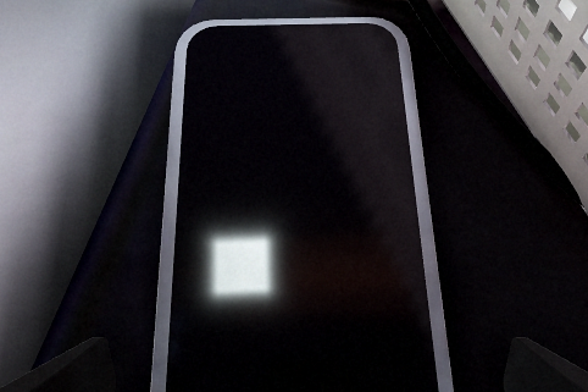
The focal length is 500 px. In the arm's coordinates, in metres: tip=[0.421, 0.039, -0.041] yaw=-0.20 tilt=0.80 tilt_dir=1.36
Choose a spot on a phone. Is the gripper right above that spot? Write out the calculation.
Phone: pixel (273, 274)
Where the gripper would land: (309, 363)
Error right in the image: about -0.010 m
Error up in the image: about 0.024 m
Image right, in the arm's axes = (cos(yaw), sin(yaw)) = (cos(-0.20), sin(-0.20)) = (0.980, -0.199)
Image up, in the arm's axes = (-sin(yaw), cos(yaw)) = (0.199, 0.980)
Move = error right * image right + error up * image up = -0.010 * (0.980, -0.199) + 0.024 * (0.199, 0.980) = (-0.005, 0.026) m
Target = tip + move = (0.421, 0.039) + (-0.005, 0.026) = (0.416, 0.065) m
Length of the move = sqrt((-0.005)^2 + 0.026^2) = 0.026 m
Lined up (within 0.02 m)? 0.026 >= 0.02, so no
